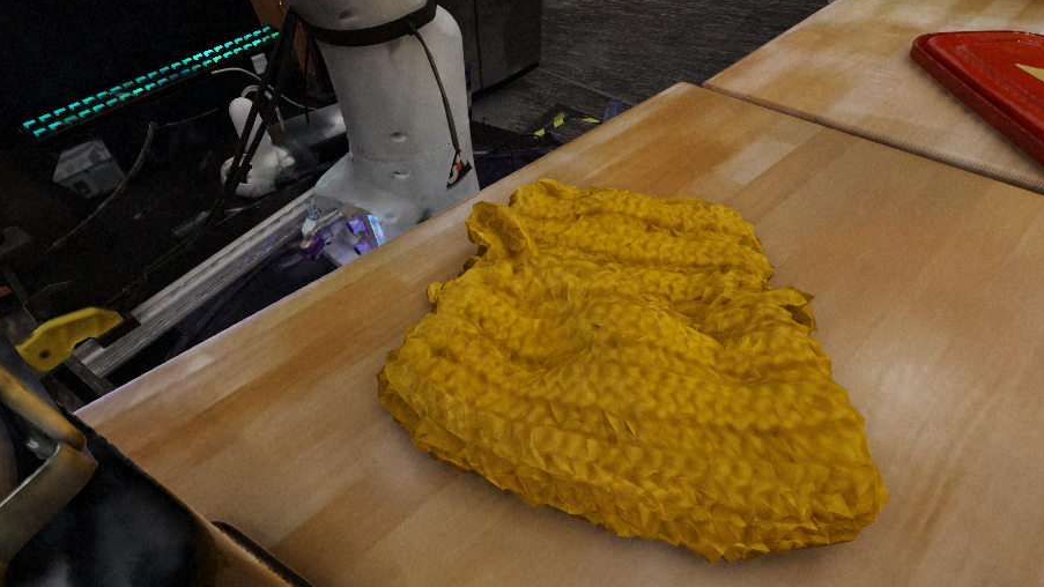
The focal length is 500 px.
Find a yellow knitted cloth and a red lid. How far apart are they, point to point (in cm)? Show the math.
Yellow knitted cloth: at (557, 366), depth ≈ 19.6 cm
Red lid: at (1023, 74), depth ≈ 37.9 cm
Gap across the image ≈ 42.7 cm
Depth gap = 37.9 − 19.6 = 18.3 cm
Straight-line distance = √(gap across the image² + depth gap²) = √(42.7² + 18.3²) = 46.5 cm
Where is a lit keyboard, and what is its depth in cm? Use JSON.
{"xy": [128, 94], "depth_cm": 70.5}
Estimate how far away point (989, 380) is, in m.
0.22
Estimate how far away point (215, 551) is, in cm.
7.6
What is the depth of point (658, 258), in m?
0.26
